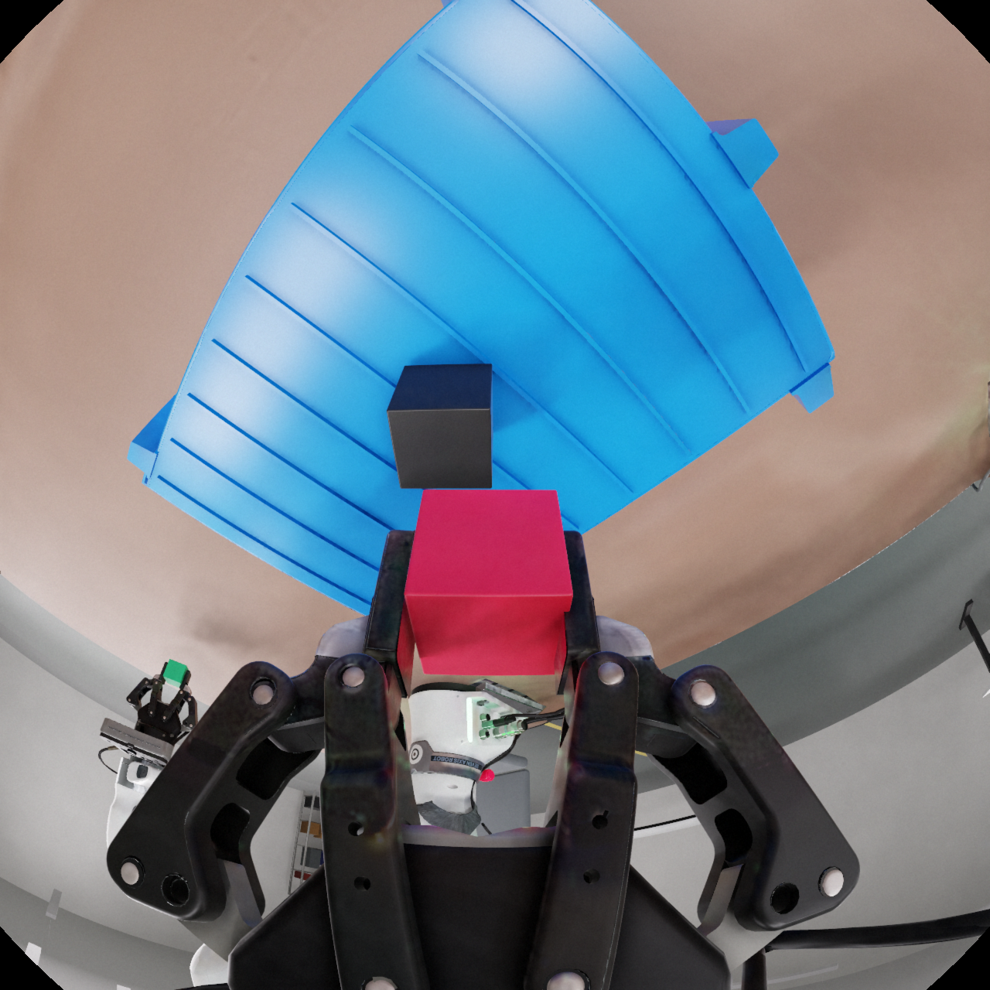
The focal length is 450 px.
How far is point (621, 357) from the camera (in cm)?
17.2
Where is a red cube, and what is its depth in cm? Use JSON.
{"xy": [486, 600], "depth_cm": 9.2}
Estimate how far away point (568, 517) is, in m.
0.233
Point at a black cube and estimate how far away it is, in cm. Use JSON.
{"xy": [429, 435], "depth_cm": 15.4}
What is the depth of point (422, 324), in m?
0.164
